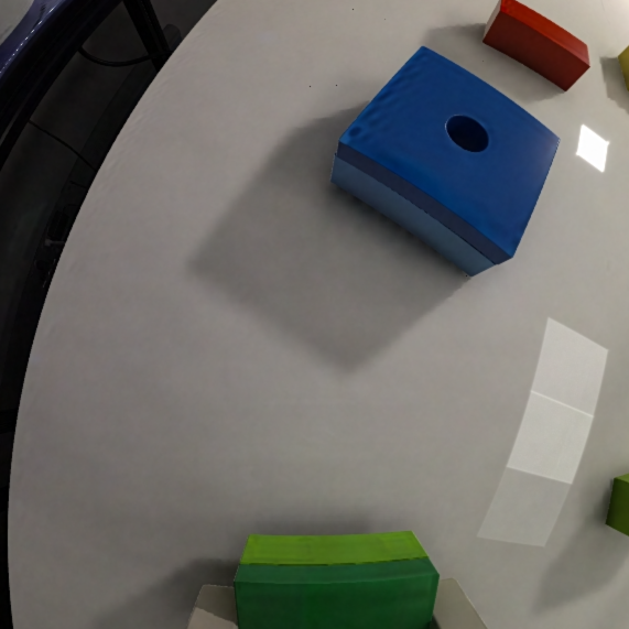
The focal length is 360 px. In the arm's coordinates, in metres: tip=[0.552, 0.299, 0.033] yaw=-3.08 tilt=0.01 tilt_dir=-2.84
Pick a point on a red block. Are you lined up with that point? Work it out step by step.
Red block: pixel (514, 41)
Where the gripper would land: (327, 575)
Gap right in the image: about 0.108 m
Gap up in the image: about 0.268 m
Image right, in the arm's axes = (cos(yaw), sin(yaw)) = (cos(-3.08), sin(-3.08)) = (-0.998, -0.062)
Image up, in the arm's axes = (-sin(yaw), cos(yaw)) = (0.062, -0.998)
Move = gap right * image right + gap up * image up = 0.108 * (-0.998, -0.062) + 0.268 * (0.062, -0.998) = (-0.091, -0.274) m
Target = tip + move = (0.552, 0.299) + (-0.091, -0.274) = (0.461, 0.025) m
Length of the move = sqrt((-0.091)^2 + (-0.274)^2) = 0.289 m
Lined up (within 0.02 m)? 0.289 >= 0.02, so no
